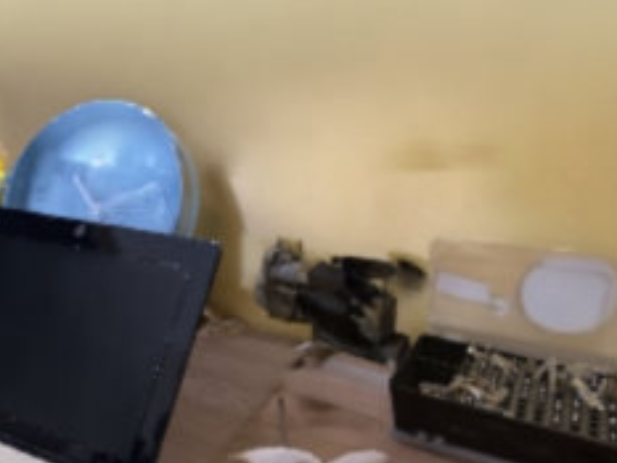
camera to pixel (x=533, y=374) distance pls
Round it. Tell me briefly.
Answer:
Its depth is about 39 cm.
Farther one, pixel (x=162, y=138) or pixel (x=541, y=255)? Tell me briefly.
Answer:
Pixel (x=162, y=138) is the farther one.
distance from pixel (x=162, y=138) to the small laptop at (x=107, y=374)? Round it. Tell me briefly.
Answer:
The distance is about 29 cm.
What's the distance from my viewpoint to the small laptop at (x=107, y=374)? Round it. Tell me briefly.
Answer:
Roughly 36 cm.
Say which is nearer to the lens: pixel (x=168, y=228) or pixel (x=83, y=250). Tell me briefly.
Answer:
Pixel (x=83, y=250) is nearer the lens.
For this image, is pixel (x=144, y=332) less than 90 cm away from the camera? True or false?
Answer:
true
